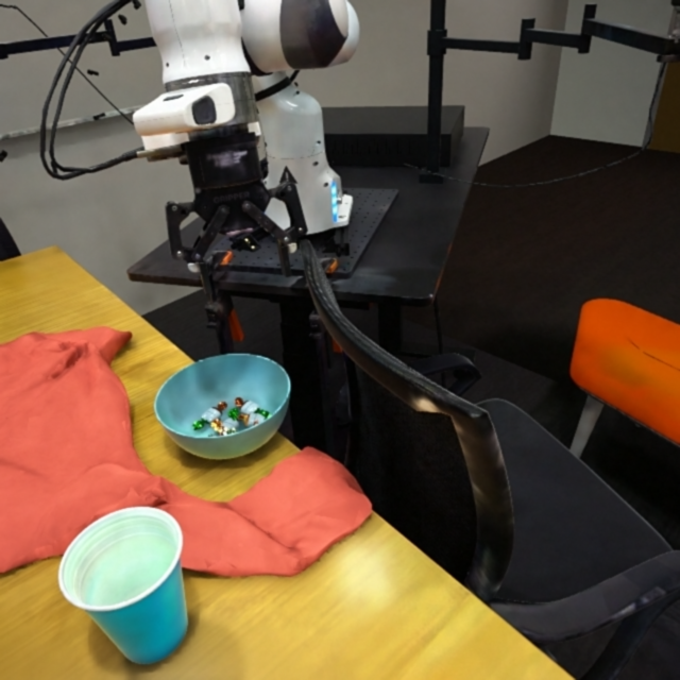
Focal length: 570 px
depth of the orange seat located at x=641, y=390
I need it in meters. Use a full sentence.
From the viewpoint of this photo, the orange seat located at x=641, y=390 is 1.35 metres away.
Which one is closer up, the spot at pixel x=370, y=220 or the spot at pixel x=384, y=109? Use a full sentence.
Of the spot at pixel x=370, y=220 and the spot at pixel x=384, y=109, the one in front from the camera's view is the spot at pixel x=370, y=220.
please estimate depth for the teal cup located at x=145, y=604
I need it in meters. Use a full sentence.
Looking through the camera, the teal cup located at x=145, y=604 is about 0.44 metres away.
